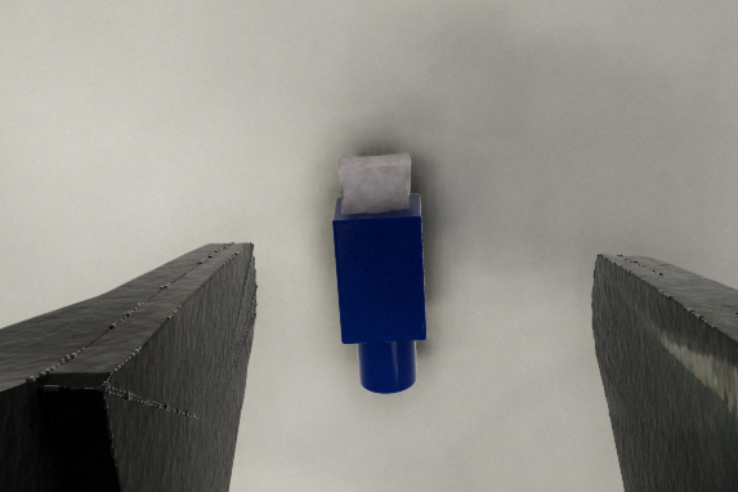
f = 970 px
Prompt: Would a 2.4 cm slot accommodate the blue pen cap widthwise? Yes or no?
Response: Yes

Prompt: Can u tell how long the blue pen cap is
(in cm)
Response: 4.0 cm

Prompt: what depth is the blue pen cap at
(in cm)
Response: 15.2 cm

